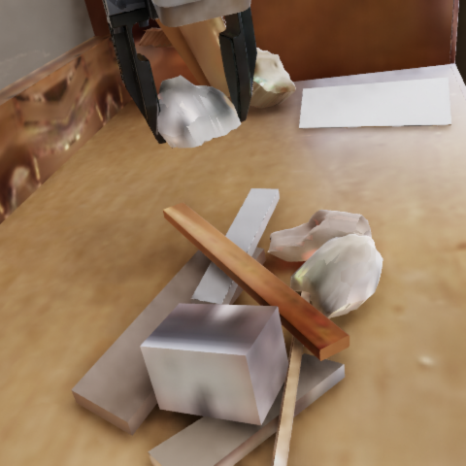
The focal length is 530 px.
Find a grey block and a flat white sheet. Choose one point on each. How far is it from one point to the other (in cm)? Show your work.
Grey block: pixel (223, 379), depth ~ 21.2 cm
Flat white sheet: pixel (375, 113), depth ~ 49.4 cm
Gap in the image plane ~ 24.1 cm
Depth gap = 49.4 - 21.2 = 28.2 cm
Total distance = sqrt(gap in the image plane**2 + depth gap**2) = sqrt(24.1**2 + 28.2**2) = 37.1 cm
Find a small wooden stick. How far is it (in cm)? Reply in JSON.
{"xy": [279, 446], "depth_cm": 20.0}
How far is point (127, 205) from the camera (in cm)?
44.1
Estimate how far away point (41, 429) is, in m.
0.253
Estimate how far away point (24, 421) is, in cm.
25.9
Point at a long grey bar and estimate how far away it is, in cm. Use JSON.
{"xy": [255, 225], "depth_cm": 33.7}
